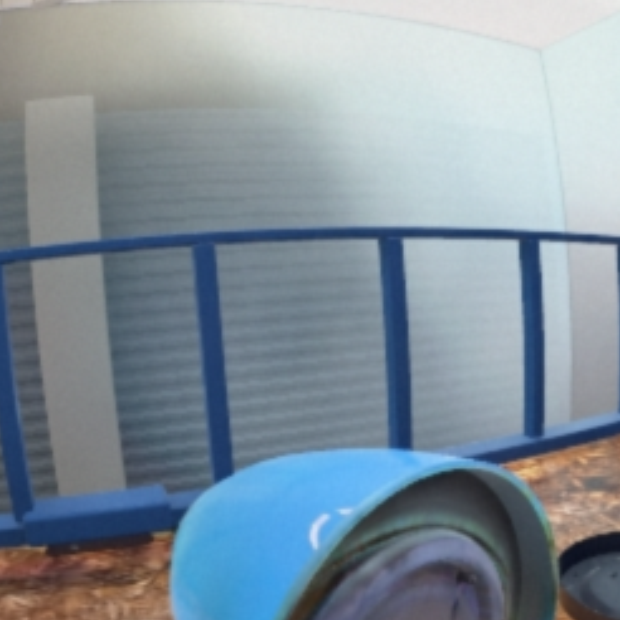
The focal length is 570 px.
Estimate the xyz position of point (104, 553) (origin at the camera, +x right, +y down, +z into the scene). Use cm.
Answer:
(-19.5, 23.0, 47.8)

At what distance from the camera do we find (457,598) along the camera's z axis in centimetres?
20.5

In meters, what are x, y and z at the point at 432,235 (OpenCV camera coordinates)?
(0.146, -0.090, 0.664)

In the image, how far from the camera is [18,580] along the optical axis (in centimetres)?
41.1

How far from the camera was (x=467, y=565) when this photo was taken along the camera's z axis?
202 millimetres

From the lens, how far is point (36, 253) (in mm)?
509

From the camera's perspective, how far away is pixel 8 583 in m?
0.405

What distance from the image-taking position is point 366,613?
0.173 metres

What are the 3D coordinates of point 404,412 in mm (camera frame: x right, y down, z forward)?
(112, 118, 651)

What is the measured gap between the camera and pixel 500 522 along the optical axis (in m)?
0.230

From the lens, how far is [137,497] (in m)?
0.544

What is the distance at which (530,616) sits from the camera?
228 millimetres
